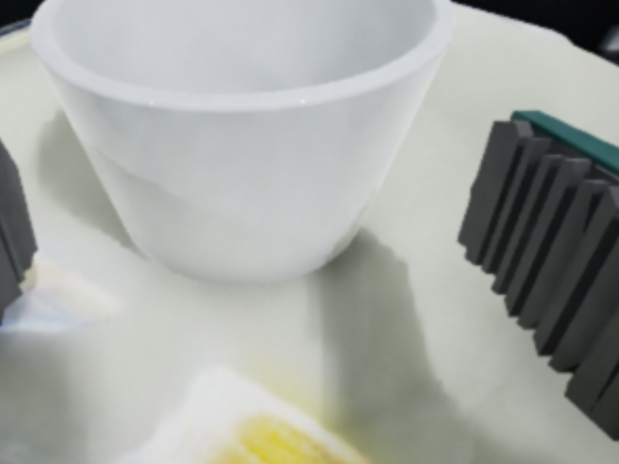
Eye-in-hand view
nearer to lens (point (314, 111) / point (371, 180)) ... point (314, 111)
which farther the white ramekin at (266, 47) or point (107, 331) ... white ramekin at (266, 47)
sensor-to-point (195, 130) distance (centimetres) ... 6
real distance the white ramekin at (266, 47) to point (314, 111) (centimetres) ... 7
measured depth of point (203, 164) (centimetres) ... 7
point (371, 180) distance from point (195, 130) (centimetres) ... 4
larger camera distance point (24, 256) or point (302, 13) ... point (302, 13)
